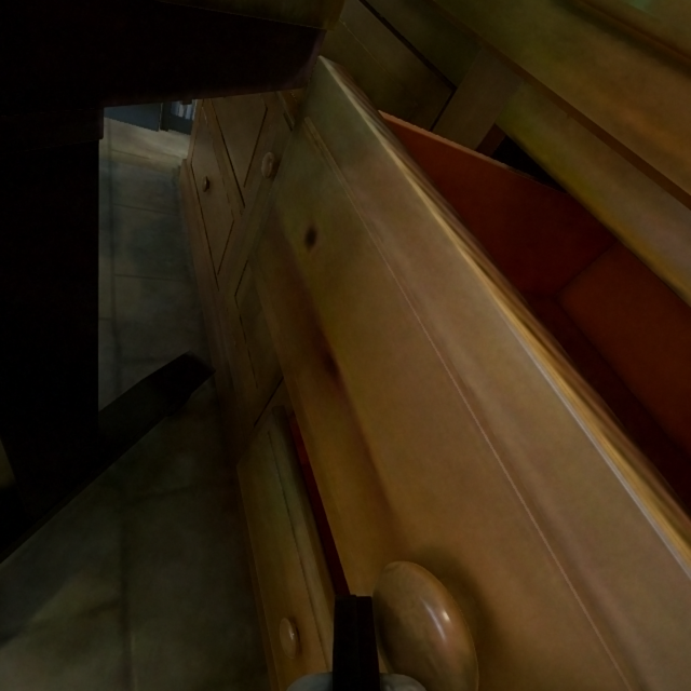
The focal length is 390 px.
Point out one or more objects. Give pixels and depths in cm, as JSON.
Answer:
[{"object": "drawer", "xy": [242, 141], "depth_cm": 79.4}]

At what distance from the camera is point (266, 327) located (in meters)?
0.704

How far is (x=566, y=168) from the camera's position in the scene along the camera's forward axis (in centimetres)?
25.1

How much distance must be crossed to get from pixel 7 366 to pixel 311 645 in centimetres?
42.6

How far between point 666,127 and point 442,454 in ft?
0.658

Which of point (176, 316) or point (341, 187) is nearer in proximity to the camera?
point (341, 187)

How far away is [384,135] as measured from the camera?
180 mm

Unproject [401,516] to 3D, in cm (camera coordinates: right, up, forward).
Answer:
(2.2, -6.8, 15.3)

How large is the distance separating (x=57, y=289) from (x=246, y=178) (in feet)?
1.849

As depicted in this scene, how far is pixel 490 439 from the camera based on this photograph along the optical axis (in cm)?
12.0

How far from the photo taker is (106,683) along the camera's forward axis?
0.561m

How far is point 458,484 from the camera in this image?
5.08 inches

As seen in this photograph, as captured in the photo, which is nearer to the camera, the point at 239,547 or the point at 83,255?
the point at 83,255

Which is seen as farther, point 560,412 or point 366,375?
point 366,375

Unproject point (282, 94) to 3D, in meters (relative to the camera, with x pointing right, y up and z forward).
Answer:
(-0.099, 0.394, 0.604)

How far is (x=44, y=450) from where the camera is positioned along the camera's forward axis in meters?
0.430

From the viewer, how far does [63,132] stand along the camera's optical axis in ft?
0.726

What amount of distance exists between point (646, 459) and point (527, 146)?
0.809ft
